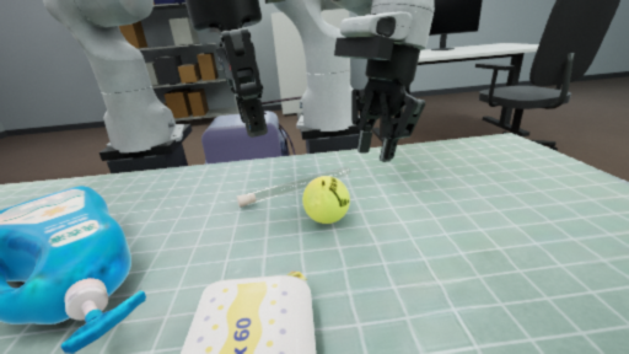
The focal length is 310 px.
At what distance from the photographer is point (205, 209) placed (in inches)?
19.68

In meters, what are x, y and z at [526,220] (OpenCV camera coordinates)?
(0.284, 0.058, 0.410)

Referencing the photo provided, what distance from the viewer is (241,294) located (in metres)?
0.266

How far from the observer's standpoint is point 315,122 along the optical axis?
793 mm

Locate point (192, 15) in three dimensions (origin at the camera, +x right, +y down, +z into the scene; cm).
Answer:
(-12.3, -16.3, 30.8)

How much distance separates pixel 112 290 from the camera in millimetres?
320

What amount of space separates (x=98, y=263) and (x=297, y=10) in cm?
62.2

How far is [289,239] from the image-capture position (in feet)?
1.350

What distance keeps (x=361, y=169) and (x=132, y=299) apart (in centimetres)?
43.1

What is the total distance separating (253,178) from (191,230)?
17.6cm

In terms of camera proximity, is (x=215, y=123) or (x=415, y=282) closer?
(x=415, y=282)

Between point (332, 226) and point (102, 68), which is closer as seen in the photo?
point (332, 226)

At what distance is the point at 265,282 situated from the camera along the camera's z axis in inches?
10.93

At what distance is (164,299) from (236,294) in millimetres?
118

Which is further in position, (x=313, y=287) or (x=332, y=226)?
(x=332, y=226)

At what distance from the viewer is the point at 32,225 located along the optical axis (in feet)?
1.140

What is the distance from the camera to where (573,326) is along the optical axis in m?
0.268
